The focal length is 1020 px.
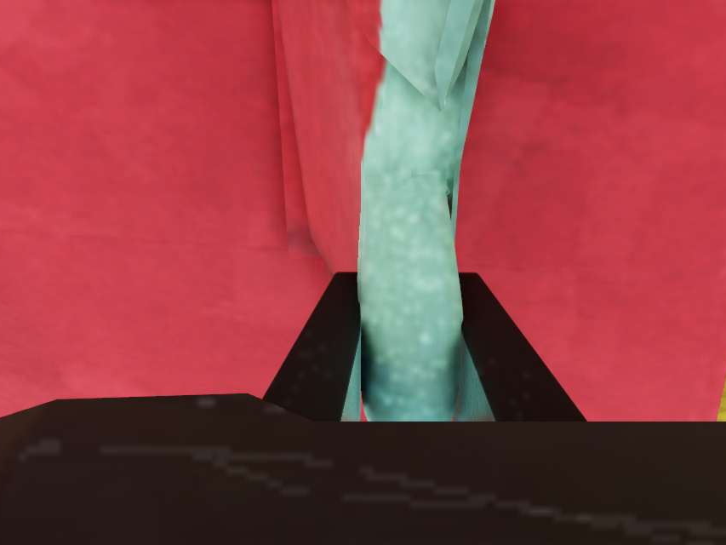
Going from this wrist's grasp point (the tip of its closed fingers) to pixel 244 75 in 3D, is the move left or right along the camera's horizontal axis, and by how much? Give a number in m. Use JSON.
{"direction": "left", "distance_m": 0.028}

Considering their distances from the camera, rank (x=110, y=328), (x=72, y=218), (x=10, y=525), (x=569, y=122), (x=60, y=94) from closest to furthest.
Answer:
1. (x=10, y=525)
2. (x=569, y=122)
3. (x=60, y=94)
4. (x=72, y=218)
5. (x=110, y=328)

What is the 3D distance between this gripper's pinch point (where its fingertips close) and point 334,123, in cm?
3.3

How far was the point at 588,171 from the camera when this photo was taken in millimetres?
183

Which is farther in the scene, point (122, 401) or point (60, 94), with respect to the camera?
point (60, 94)

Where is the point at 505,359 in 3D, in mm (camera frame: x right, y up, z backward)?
(17, -10, -122)

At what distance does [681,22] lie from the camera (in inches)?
6.30

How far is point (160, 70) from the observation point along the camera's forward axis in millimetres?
190

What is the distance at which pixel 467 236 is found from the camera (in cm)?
19.8

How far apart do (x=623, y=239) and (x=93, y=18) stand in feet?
0.349

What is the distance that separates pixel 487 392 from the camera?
117 mm

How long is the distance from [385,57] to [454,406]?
0.151ft

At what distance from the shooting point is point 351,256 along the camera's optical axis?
0.165 m

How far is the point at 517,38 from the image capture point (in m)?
0.167

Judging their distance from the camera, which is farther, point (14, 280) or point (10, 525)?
point (14, 280)

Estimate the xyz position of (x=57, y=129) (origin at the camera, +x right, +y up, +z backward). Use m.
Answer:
(-0.062, 0.029, -0.204)

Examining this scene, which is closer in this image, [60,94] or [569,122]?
[569,122]

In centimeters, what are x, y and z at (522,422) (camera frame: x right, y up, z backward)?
(0.5, -0.4, -3.0)

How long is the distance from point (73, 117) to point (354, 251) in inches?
2.95

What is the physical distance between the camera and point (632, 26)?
0.531ft

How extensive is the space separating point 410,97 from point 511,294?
0.296 feet

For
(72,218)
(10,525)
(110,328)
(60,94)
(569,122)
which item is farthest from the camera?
(110,328)

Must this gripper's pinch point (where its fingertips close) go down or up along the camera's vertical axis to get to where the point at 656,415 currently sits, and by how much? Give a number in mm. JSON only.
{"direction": "down", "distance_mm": 28}

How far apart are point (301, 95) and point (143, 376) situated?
109mm

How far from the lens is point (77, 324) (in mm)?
246

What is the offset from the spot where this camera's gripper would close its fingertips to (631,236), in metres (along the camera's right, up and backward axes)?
(0.045, 0.011, -0.046)
